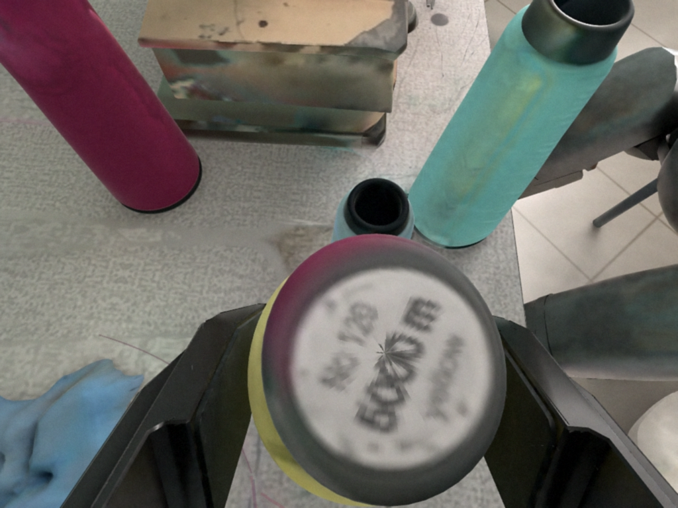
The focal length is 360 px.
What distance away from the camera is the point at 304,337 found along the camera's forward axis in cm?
5.1

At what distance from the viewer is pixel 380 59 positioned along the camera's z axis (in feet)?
0.74

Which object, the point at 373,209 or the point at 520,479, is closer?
the point at 520,479

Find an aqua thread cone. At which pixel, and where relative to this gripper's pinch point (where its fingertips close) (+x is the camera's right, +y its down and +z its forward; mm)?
[503,155], offset (77, -66, 73)

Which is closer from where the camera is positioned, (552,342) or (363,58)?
(363,58)

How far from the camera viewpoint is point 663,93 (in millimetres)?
342

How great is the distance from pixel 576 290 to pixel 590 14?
292 mm

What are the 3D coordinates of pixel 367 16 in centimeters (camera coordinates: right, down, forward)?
(1.8, -15.1, 22.9)

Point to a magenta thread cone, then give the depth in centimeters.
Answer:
[108,111], 19.7 centimeters

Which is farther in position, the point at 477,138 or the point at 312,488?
the point at 477,138

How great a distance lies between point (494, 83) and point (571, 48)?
0.03 m

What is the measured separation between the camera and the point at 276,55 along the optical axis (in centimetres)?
22.8

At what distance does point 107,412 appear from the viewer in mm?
219

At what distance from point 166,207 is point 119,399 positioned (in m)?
0.14

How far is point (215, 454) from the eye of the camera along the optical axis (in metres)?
0.06

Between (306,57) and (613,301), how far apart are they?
1.099 feet

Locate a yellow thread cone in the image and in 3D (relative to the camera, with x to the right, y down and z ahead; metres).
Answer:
(379, 419), at (0.005, 0.022, 0.048)

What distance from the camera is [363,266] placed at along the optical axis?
0.06 meters

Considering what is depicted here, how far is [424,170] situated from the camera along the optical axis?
0.24 metres

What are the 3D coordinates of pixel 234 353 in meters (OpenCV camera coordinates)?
(-0.021, 0.020, 0.072)
